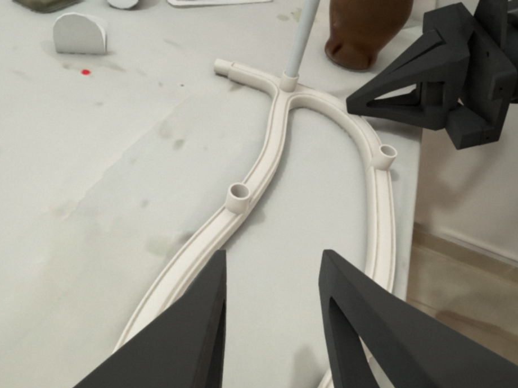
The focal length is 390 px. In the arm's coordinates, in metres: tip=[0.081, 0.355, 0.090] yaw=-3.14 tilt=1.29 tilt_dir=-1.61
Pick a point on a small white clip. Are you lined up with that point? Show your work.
Small white clip: at (80, 36)
Where the gripper would land, going straight down: (229, 366)
Gap right in the image ≈ -0.136 m
Gap up in the image ≈ 0.267 m
Image right, in the arm's axes = (cos(yaw), sin(yaw)) = (cos(-3.14), sin(-3.14)) = (-1.000, -0.002)
Image up, in the arm's axes = (-sin(yaw), cos(yaw)) = (0.002, -1.000)
Move = gap right × image right + gap up × image up = -0.136 × (-1.000, -0.002) + 0.267 × (0.002, -1.000) = (0.137, -0.267) m
Target = tip + move = (0.081, 0.355) + (0.137, -0.267) = (0.218, 0.088) m
Length of the move = √(0.137² + (-0.267)²) = 0.300 m
Lined up (within 0.02 m)? 0.300 ≥ 0.02, so no
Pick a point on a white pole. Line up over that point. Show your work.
White pole: at (292, 72)
Where the gripper would land, going straight down: (229, 366)
Gap right in the image ≈ 0.044 m
Gap up in the image ≈ 0.234 m
Image right, in the arm's axes = (cos(yaw), sin(yaw)) = (cos(-3.14), sin(-3.14)) = (-1.000, -0.002)
Image up, in the arm's axes = (-sin(yaw), cos(yaw)) = (0.002, -1.000)
Move = gap right × image right + gap up × image up = 0.044 × (-1.000, -0.002) + 0.234 × (0.002, -1.000) = (-0.044, -0.234) m
Target = tip + move = (0.081, 0.355) + (-0.044, -0.234) = (0.037, 0.121) m
Length of the move = √((-0.044)² + (-0.234)²) = 0.238 m
Lined up already (within 0.02 m)? 0.238 ≥ 0.02, so no
